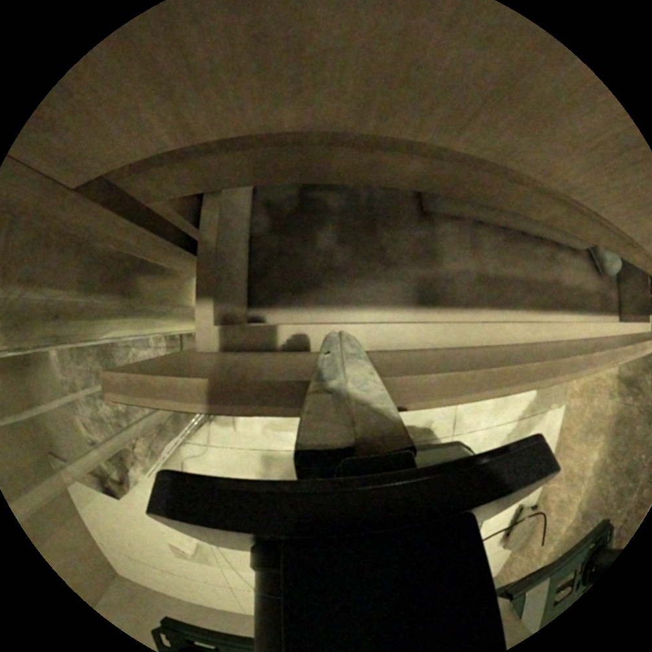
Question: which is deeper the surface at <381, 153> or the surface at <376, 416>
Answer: the surface at <381, 153>

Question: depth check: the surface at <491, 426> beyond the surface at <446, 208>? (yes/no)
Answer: yes

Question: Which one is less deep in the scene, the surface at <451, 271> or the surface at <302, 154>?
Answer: the surface at <302, 154>

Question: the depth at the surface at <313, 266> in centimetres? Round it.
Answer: 33cm

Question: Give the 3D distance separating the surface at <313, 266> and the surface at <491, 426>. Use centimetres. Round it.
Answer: 73cm

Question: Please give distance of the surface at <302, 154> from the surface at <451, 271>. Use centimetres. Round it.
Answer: 30cm

